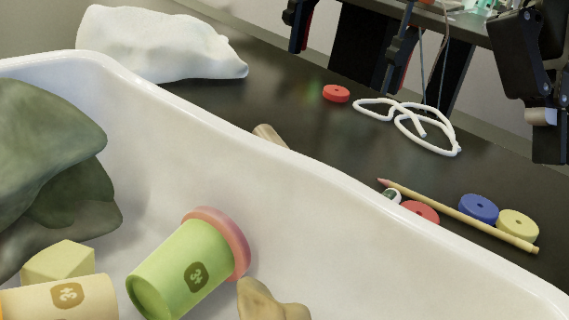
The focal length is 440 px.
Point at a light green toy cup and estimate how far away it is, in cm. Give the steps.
Position in the image: (197, 266)
Edges: (157, 248), (203, 297)
Size in pixels = √((203 − 157)² + (297 − 248)²) = 67 px
Actual size ≈ 3.9 cm
Distance from the camera = focal length × actual size ÷ size in pixels = 440 × 3.9 ÷ 67 = 25.6 cm
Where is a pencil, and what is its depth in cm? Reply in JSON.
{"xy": [465, 218], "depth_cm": 40.2}
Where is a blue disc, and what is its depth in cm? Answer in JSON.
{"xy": [471, 203], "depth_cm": 41.8}
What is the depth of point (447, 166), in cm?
49.6
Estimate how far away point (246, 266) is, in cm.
27.1
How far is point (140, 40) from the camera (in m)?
0.51
